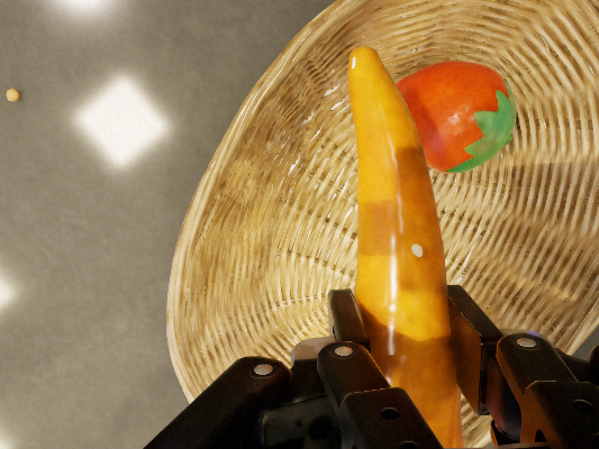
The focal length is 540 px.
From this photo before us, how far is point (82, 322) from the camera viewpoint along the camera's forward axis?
270 mm

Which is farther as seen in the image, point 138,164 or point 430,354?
point 138,164

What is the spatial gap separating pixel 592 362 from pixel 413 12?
13.4 cm

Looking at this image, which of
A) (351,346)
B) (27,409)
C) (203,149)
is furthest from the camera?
(27,409)

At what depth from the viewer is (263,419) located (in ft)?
0.359

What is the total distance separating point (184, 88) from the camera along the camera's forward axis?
0.242 metres

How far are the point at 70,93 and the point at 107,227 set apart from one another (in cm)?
6.3

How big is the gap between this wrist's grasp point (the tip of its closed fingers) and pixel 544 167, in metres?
0.115

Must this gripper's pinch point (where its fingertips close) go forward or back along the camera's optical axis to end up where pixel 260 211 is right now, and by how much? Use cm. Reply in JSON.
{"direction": "forward", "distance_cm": 6.9}

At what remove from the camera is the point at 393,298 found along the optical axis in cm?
14.6

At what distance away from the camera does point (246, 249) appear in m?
0.238

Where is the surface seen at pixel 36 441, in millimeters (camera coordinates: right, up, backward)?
(-141, -117, -287)

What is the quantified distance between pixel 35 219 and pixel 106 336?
0.221 feet

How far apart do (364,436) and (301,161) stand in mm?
169

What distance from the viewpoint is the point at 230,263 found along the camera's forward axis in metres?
0.233

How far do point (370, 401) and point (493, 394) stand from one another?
4.8 cm

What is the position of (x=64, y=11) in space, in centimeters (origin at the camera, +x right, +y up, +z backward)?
(-10.2, 9.2, -23.2)

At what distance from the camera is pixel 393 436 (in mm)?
85

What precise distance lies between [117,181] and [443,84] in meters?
0.151

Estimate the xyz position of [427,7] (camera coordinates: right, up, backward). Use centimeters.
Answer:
(4.6, 7.8, -19.5)

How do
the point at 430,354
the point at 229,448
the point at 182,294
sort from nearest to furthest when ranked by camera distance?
the point at 229,448 → the point at 430,354 → the point at 182,294

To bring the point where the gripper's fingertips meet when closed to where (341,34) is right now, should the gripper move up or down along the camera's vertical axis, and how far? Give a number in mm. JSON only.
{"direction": "up", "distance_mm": 95}

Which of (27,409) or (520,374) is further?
(27,409)

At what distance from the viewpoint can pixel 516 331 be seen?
138 mm

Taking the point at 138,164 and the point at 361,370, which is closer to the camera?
the point at 361,370

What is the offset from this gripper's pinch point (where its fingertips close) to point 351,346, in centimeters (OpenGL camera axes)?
(-1.7, 0.1, 4.6)

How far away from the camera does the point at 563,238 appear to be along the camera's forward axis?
0.751ft
